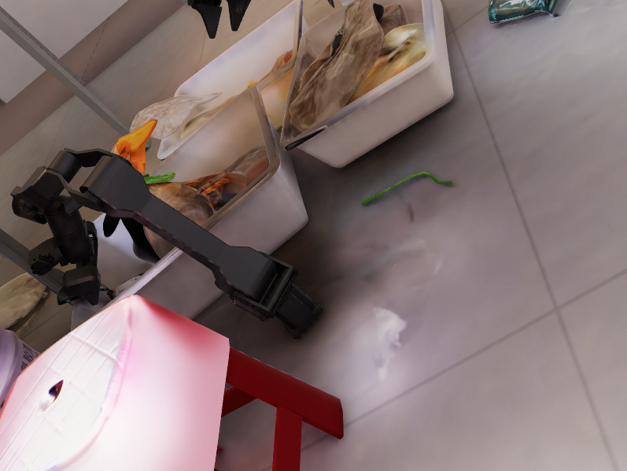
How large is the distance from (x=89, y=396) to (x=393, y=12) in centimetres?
103.5

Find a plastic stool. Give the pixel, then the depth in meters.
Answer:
[127, 443], 0.858 meters

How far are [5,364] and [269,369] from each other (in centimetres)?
40.7

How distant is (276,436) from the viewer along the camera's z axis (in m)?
1.026

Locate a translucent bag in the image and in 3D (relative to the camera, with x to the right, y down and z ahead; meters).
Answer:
(169, 110), at (-0.323, -0.280, 1.871)

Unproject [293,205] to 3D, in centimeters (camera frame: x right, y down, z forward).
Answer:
(-3.6, -5.5, 149.1)

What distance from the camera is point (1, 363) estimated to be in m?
1.221

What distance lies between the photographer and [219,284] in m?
1.302

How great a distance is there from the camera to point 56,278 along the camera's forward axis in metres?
1.763

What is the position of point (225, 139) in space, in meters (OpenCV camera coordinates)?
(-0.186, -0.202, 1.759)

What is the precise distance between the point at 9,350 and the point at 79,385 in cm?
37.4

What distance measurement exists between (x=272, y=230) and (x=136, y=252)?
1.264 ft

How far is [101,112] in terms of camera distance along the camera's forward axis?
7.603ft

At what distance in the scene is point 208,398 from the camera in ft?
3.188

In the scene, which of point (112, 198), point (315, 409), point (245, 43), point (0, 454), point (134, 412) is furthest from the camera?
point (245, 43)

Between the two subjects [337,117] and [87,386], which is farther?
[337,117]

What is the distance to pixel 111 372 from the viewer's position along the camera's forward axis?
898 millimetres

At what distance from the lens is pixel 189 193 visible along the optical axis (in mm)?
1594

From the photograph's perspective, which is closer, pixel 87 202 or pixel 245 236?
pixel 87 202
